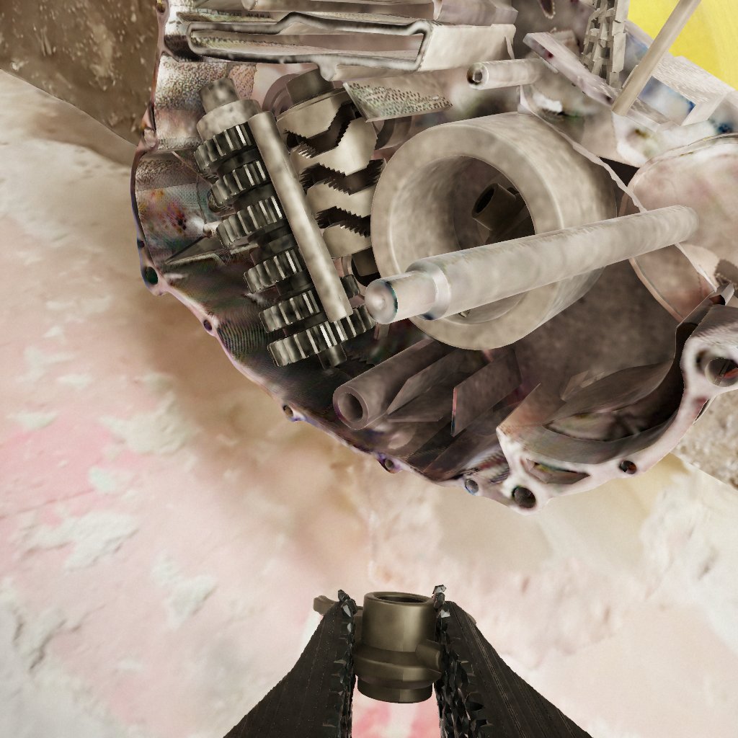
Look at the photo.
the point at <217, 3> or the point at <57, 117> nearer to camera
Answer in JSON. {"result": "point at <217, 3>"}
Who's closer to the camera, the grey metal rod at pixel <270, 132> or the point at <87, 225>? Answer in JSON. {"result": "grey metal rod at pixel <270, 132>"}
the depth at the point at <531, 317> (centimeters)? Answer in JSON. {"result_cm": 22.4}
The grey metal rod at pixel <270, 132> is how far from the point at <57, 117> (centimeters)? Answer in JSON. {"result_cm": 64.5}
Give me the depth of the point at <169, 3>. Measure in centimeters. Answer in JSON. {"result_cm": 25.9}
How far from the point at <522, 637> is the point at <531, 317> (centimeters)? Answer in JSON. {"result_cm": 24.6}
